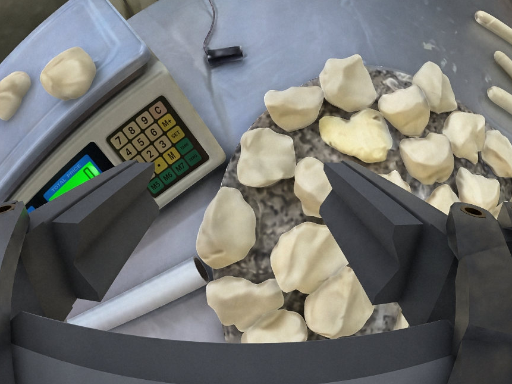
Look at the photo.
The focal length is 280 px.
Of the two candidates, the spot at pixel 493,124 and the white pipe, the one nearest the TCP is the white pipe.
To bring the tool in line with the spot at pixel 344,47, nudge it right.
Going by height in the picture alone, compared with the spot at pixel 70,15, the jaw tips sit lower.
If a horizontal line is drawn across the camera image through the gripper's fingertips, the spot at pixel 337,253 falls below it.
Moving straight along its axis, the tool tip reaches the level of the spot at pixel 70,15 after 20.3 centimetres.
